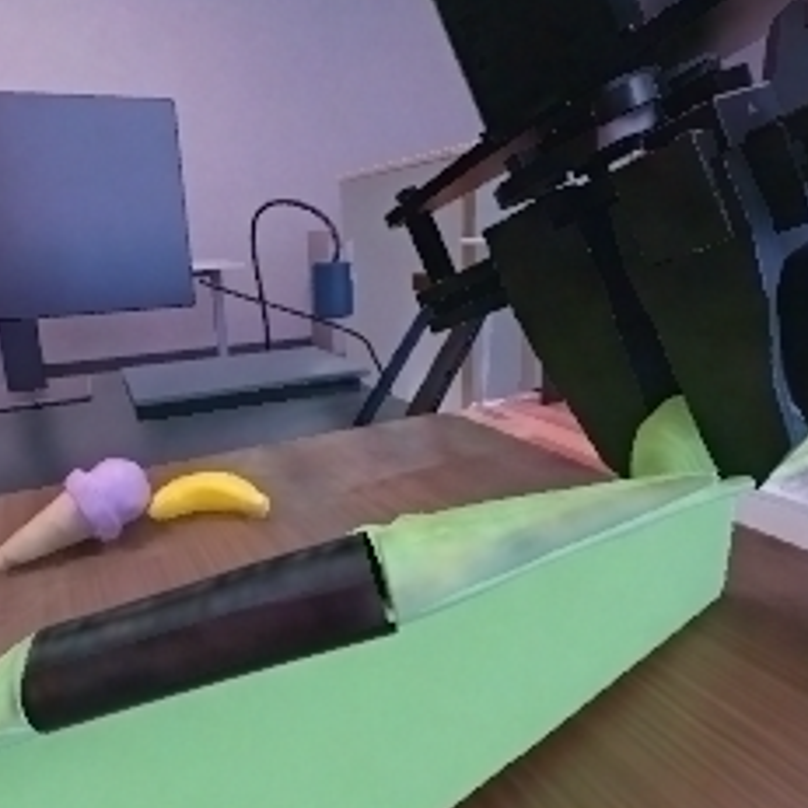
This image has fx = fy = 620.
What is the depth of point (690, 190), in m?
0.077
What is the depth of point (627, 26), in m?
0.079
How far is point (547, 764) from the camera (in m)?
0.188
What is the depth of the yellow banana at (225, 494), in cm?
35.8
